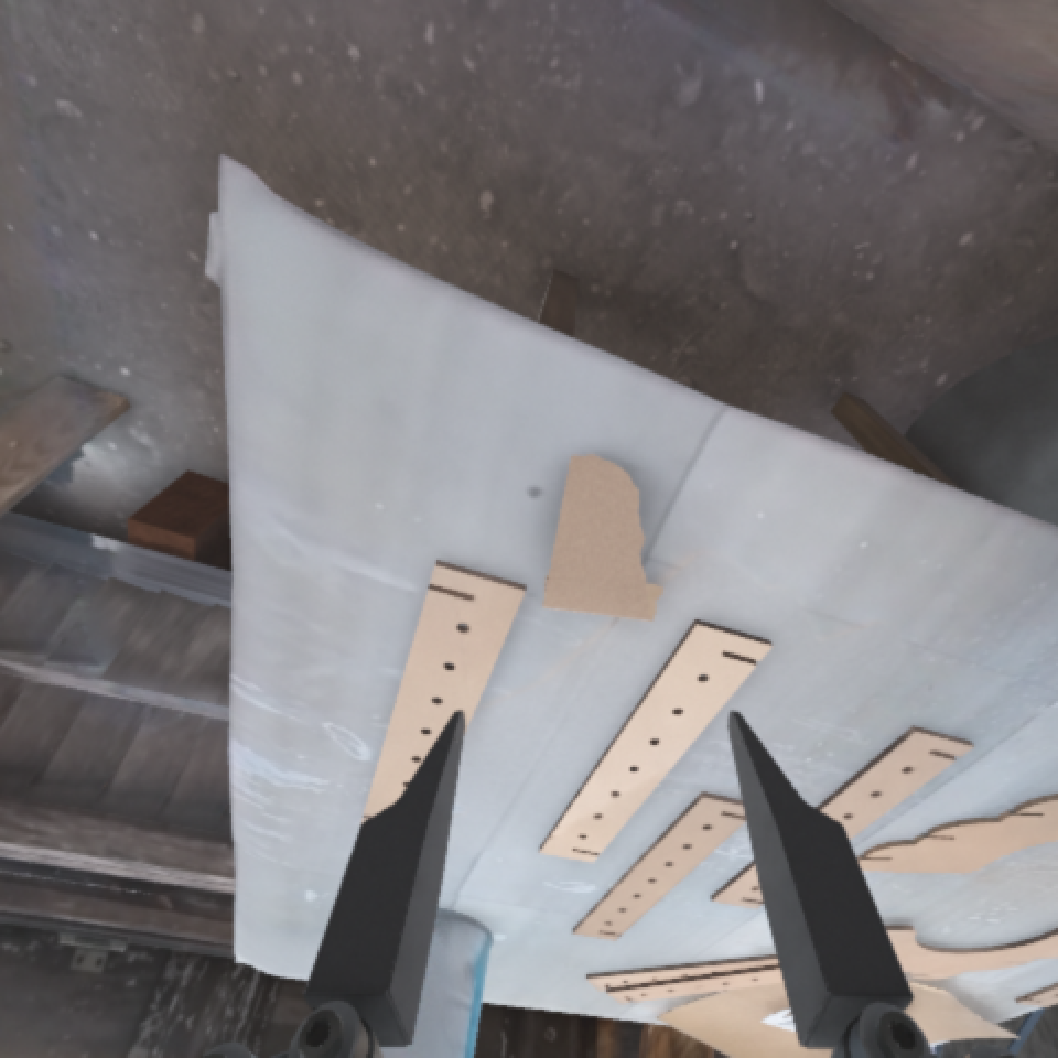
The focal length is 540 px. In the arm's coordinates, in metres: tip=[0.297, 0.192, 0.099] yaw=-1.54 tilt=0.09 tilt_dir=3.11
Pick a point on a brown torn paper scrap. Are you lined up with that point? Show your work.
Brown torn paper scrap: at (611, 585)
Spot straight below the gripper: (596, 589)
Error right in the image ~ 0.005 m
Error up in the image ~ 0.001 m
Image right, in the arm's axes = (cos(yaw), sin(yaw)) = (cos(-1.54), sin(-1.54)) = (0.031, -1.000)
Image up, in the arm's axes = (-sin(yaw), cos(yaw)) = (1.000, 0.031)
Move = error right * image right + error up * image up = 0.005 * (0.031, -1.000) + 0.001 * (1.000, 0.031) = (0.001, -0.005) m
Target = tip + move = (0.297, 0.192) + (0.001, -0.005) = (0.298, 0.187) m
Distance to move = sqrt(0.001**2 + (-0.005)**2) = 0.005 m
Lined up (within 0.02 m)? 0.005 < 0.02, so yes
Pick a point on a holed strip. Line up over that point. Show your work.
Holed strip: at (587, 818)
Spot straight below the gripper: (596, 589)
Error right in the image ~ -0.004 m
Error up in the image ~ -0.186 m
Image right, in the arm's axes = (cos(yaw), sin(yaw)) = (cos(-1.54), sin(-1.54)) = (0.031, -1.000)
Image up, in the arm's axes = (-sin(yaw), cos(yaw)) = (1.000, 0.031)
Move = error right * image right + error up * image up = -0.004 * (0.031, -1.000) + (-0.186) * (1.000, 0.031) = (-0.186, -0.002) m
Target = tip + move = (0.297, 0.192) + (-0.186, -0.002) = (0.111, 0.190) m
Distance to move = sqrt((-0.186)**2 + (-0.002)**2) = 0.186 m
Lined up to begin with (within 0.02 m)? 0.186 >= 0.02, so no
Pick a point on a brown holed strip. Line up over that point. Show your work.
Brown holed strip: at (865, 792)
Spot straight below the gripper: (596, 589)
Error right in the image ~ 0.140 m
Error up in the image ~ -0.158 m
Image right, in the arm's axes = (cos(yaw), sin(yaw)) = (cos(-1.54), sin(-1.54)) = (0.031, -1.000)
Image up, in the arm's axes = (-sin(yaw), cos(yaw)) = (1.000, 0.031)
Move = error right * image right + error up * image up = 0.140 * (0.031, -1.000) + (-0.158) * (1.000, 0.031) = (-0.154, -0.145) m
Target = tip + move = (0.297, 0.192) + (-0.154, -0.145) = (0.143, 0.047) m
Distance to move = sqrt((-0.154)**2 + (-0.145)**2) = 0.212 m
Lined up to begin with (within 0.02 m)? 0.212 >= 0.02, so no
